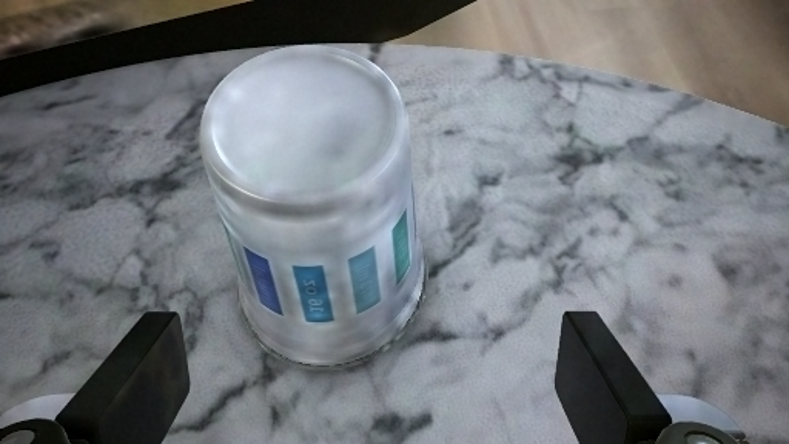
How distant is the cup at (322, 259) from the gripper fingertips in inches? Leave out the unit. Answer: 2.0
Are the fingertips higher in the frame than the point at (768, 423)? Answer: yes
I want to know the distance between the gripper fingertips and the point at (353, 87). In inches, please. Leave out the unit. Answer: 3.3
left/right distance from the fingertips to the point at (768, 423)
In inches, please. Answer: 6.9 to the right
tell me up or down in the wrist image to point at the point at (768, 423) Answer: down
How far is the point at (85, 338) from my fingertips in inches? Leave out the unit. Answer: 7.6
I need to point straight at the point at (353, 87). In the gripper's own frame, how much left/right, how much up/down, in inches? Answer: 0.4 to the left, then 2.0 up
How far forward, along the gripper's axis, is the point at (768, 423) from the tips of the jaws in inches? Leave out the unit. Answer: 3.3
